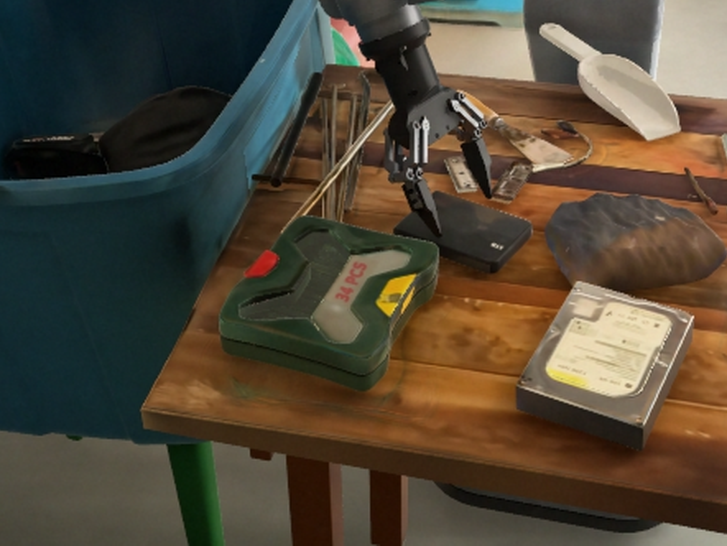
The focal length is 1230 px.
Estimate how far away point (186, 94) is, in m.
1.680
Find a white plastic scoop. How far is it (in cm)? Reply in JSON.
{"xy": [609, 71], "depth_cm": 144.0}
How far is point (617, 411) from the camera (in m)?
0.950
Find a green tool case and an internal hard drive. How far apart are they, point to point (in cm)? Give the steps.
Green tool case: pixel (319, 288), depth ≈ 108.4 cm
Internal hard drive: pixel (625, 364), depth ≈ 99.2 cm
Offset in the image plane ≈ 25.2 cm
Depth offset = 108.4 - 99.2 = 9.2 cm
Total distance = sqrt(offset in the image plane^2 + depth offset^2) = sqrt(25.2^2 + 9.2^2) = 26.8 cm
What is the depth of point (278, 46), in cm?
129.3
